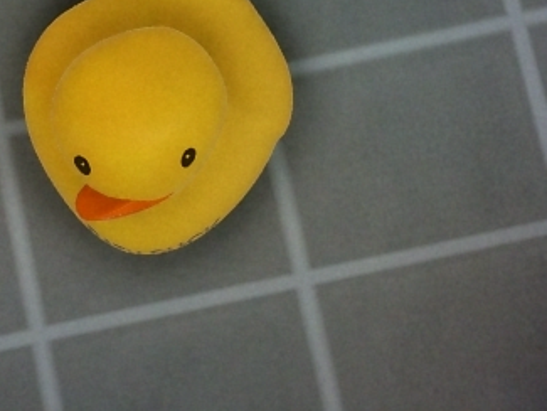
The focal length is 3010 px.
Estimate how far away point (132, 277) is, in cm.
53.1
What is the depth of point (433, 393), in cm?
51.9
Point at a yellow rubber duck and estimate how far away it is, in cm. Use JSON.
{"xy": [179, 53], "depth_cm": 50.5}
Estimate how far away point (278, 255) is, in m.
0.530
